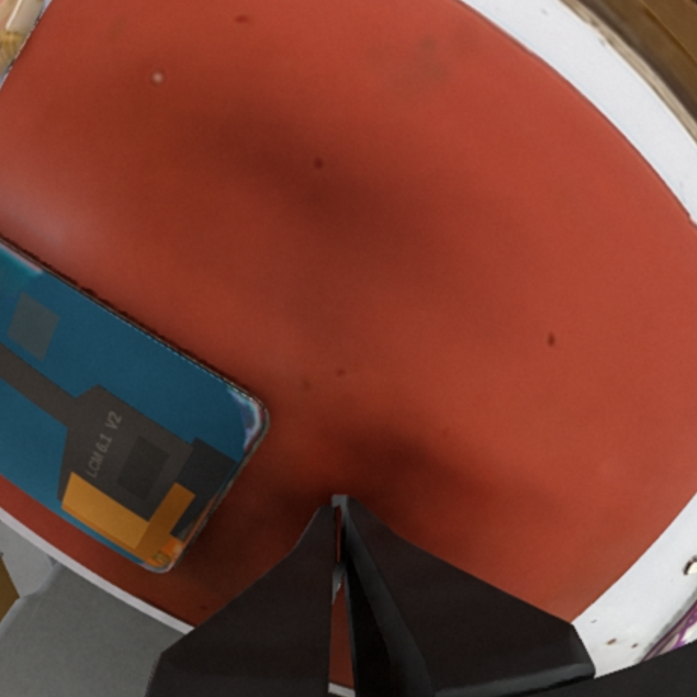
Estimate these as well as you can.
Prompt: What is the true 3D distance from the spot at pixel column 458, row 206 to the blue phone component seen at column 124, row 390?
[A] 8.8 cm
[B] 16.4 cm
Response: A

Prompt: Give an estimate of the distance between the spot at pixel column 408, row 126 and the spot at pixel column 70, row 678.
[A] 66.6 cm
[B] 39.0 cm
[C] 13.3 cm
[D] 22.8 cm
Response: B

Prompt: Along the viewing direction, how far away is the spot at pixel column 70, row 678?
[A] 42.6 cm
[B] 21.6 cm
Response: B

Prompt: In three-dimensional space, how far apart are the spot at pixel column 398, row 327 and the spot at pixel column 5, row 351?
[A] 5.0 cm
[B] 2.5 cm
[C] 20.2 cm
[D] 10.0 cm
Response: D

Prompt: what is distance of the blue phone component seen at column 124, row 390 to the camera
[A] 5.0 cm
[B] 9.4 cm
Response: B

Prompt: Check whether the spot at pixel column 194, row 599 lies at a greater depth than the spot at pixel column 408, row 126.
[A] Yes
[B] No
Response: A

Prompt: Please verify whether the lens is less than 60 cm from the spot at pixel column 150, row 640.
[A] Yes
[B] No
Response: A

